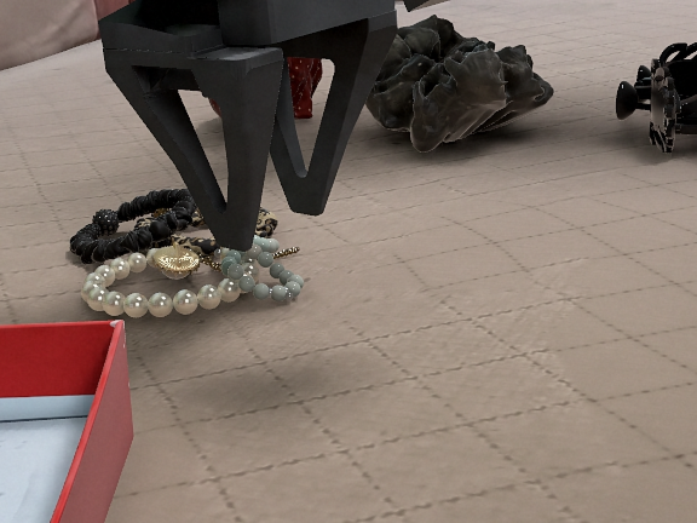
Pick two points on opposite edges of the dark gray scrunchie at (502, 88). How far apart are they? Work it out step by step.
Real size ~ 8.8 cm
Edge pixels: (367, 108), (525, 48)
Size in pixels = sqrt((525 - 367)**2 + (108 - 48)**2) = 169 px
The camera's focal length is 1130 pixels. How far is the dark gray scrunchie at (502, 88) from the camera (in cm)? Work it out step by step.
Distance = focal length * real size / size in pixels = 1130 * 8.8 / 169 = 58.8 cm
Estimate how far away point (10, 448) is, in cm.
30.3
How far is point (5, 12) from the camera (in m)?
1.020
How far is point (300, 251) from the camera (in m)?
0.472
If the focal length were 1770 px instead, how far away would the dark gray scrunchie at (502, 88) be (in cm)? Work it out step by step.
Distance = focal length * real size / size in pixels = 1770 * 8.8 / 169 = 92.2 cm
